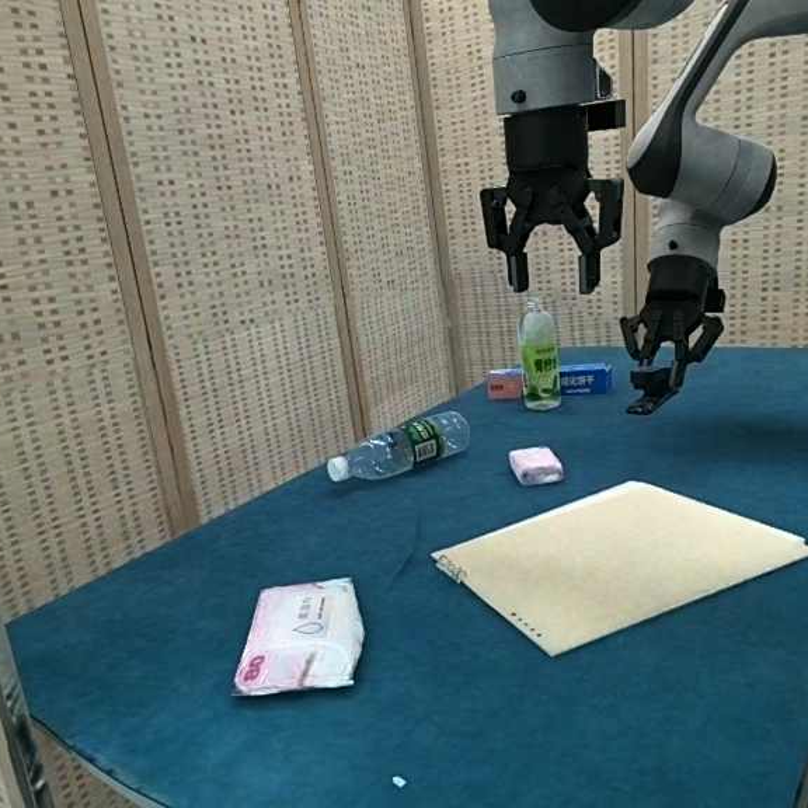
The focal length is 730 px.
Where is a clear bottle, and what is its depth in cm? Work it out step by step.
Position in the image: (536, 337)
Edges: (532, 297), (543, 409)
Size in the image = √((543 - 532)² + (409 - 297)²) = 113 px
Actual size ≈ 19.0 cm
Distance from the camera = focal length · actual size / size in the image = 730 · 19.0 / 113 = 122.7 cm
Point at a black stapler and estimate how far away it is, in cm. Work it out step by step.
Position in the image: (658, 386)
Edges: (652, 366), (652, 413)
Size in the image = 413 - 366 = 47 px
Actual size ≈ 5.9 cm
Distance from the camera = focal length · actual size / size in the image = 730 · 5.9 / 47 = 91.6 cm
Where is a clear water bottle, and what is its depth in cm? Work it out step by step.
Position in the image: (432, 435)
Edges: (401, 426), (414, 468)
Size in the image = √((414 - 401)² + (468 - 426)²) = 44 px
Actual size ≈ 6.2 cm
Distance from the camera = focal length · actual size / size in the image = 730 · 6.2 / 44 = 102.9 cm
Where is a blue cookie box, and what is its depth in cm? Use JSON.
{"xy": [596, 385], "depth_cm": 130.0}
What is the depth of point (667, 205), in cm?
101.1
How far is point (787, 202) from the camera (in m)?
1.537
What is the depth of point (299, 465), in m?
1.472
